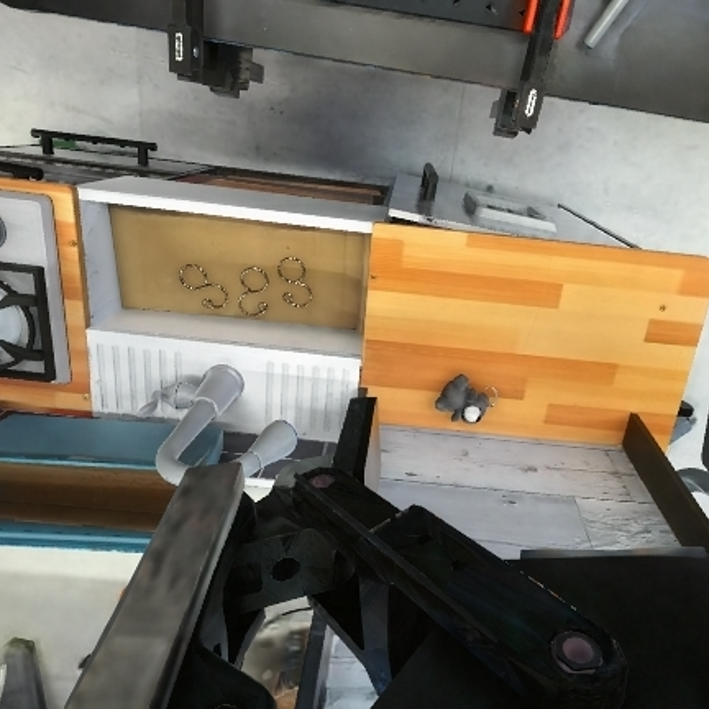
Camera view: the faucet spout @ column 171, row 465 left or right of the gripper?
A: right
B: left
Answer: B
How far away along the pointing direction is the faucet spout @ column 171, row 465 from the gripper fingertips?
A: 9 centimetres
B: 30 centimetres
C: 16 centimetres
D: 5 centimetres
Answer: B
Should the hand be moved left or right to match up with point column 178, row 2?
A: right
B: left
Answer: B
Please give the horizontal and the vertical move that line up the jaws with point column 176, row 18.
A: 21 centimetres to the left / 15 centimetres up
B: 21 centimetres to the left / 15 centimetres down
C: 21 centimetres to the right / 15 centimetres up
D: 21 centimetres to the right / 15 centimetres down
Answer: A
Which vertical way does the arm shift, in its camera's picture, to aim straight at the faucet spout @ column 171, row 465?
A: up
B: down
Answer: B
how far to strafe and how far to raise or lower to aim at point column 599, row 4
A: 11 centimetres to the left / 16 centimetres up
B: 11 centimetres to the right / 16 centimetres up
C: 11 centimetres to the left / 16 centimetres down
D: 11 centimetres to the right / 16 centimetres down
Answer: B
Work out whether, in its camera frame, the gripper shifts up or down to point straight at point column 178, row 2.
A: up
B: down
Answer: A
